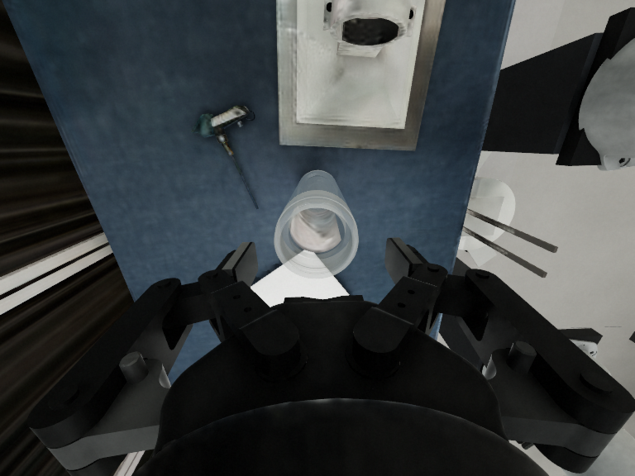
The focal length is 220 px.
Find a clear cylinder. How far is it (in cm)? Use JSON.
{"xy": [307, 195], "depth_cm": 16.9}
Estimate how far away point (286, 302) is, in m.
0.086
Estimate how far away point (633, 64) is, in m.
0.252
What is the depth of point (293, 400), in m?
0.052
